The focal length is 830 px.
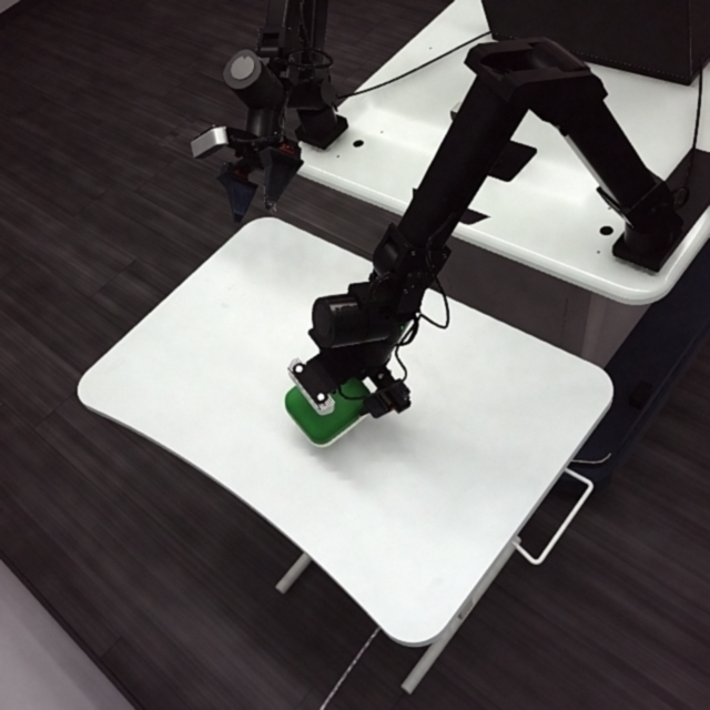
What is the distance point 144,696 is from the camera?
168.7 centimetres

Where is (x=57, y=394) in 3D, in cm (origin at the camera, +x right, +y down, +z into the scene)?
(-80.4, 10.6, 224.7)

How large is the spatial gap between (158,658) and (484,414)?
3.260 feet

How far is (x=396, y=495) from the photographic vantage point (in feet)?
3.599

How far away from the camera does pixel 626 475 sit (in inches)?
69.46

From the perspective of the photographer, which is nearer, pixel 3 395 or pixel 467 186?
pixel 467 186

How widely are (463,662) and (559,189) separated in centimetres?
91.3

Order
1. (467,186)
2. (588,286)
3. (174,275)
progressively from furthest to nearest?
1. (174,275)
2. (588,286)
3. (467,186)

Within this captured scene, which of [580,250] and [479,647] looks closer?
[580,250]

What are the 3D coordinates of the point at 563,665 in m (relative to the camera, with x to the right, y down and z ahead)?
(0.389, 0.580, 1.558)

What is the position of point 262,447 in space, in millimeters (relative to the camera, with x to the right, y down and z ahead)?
(-132, 132, 1188)

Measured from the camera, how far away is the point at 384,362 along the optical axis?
40.83 inches

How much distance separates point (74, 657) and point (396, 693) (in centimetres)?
60.6

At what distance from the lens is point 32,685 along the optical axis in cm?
102.2

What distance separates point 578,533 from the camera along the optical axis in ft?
5.605

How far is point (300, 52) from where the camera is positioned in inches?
50.76

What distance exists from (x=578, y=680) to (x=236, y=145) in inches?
44.29

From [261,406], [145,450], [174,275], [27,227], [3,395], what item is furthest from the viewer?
[27,227]

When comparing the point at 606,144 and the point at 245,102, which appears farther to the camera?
the point at 245,102

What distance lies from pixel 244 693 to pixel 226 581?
9.65 inches

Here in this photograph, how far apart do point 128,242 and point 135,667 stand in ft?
4.376

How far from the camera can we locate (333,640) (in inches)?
66.00

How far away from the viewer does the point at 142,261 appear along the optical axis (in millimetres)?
2510
